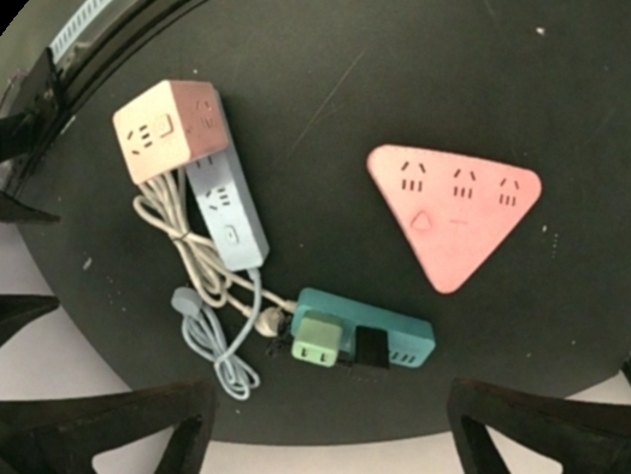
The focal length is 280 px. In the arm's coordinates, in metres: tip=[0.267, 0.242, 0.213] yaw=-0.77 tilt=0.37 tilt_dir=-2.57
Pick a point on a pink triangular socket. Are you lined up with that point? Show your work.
Pink triangular socket: pixel (446, 189)
Going straight down, the gripper lands at: (354, 206)
Error right in the picture ≈ 0.073 m
Error up in the picture ≈ 0.031 m
Picture right, in the arm's axes = (cos(yaw), sin(yaw)) = (cos(-0.77), sin(-0.77)) = (0.718, -0.696)
Picture up, in the arm's axes = (-sin(yaw), cos(yaw)) = (0.696, 0.718)
Move = error right × picture right + error up × picture up = 0.073 × (0.718, -0.696) + 0.031 × (0.696, 0.718) = (0.074, -0.029) m
Target = tip + move = (0.267, 0.242) + (0.074, -0.029) = (0.341, 0.213) m
Distance to move = √(0.074² + (-0.029)²) = 0.079 m
Lined up (within 0.02 m)? 0.079 ≥ 0.02, so no
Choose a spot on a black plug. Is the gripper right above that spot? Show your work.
Black plug: pixel (375, 353)
Going straight down, the gripper lands at: (354, 206)
Error right in the picture ≈ 0.027 m
Error up in the picture ≈ -0.119 m
Picture right, in the arm's axes = (cos(yaw), sin(yaw)) = (cos(-0.77), sin(-0.77)) = (0.718, -0.696)
Picture up, in the arm's axes = (-sin(yaw), cos(yaw)) = (0.696, 0.718)
Move = error right × picture right + error up × picture up = 0.027 × (0.718, -0.696) + (-0.119) × (0.696, 0.718) = (-0.063, -0.104) m
Target = tip + move = (0.267, 0.242) + (-0.063, -0.104) = (0.204, 0.138) m
Distance to move = √((-0.063)² + (-0.104)²) = 0.122 m
Lined up (within 0.02 m)? 0.122 ≥ 0.02, so no
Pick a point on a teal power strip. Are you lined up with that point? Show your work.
Teal power strip: pixel (417, 335)
Going straight down, the gripper lands at: (354, 206)
Error right in the picture ≈ 0.074 m
Error up in the picture ≈ -0.129 m
Picture right, in the arm's axes = (cos(yaw), sin(yaw)) = (cos(-0.77), sin(-0.77)) = (0.718, -0.696)
Picture up, in the arm's axes = (-sin(yaw), cos(yaw)) = (0.696, 0.718)
Move = error right × picture right + error up × picture up = 0.074 × (0.718, -0.696) + (-0.129) × (0.696, 0.718) = (-0.037, -0.144) m
Target = tip + move = (0.267, 0.242) + (-0.037, -0.144) = (0.230, 0.098) m
Distance to move = √((-0.037)² + (-0.144)²) = 0.149 m
Lined up (within 0.02 m)? 0.149 ≥ 0.02, so no
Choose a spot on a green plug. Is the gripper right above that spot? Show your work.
Green plug: pixel (322, 349)
Going straight down, the gripper lands at: (354, 206)
Error right in the picture ≈ -0.022 m
Error up in the picture ≈ -0.104 m
Picture right, in the arm's axes = (cos(yaw), sin(yaw)) = (cos(-0.77), sin(-0.77)) = (0.718, -0.696)
Picture up, in the arm's axes = (-sin(yaw), cos(yaw)) = (0.696, 0.718)
Move = error right × picture right + error up × picture up = -0.022 × (0.718, -0.696) + (-0.104) × (0.696, 0.718) = (-0.088, -0.059) m
Target = tip + move = (0.267, 0.242) + (-0.088, -0.059) = (0.179, 0.183) m
Distance to move = √((-0.088)² + (-0.059)²) = 0.106 m
Lined up (within 0.02 m)? 0.106 ≥ 0.02, so no
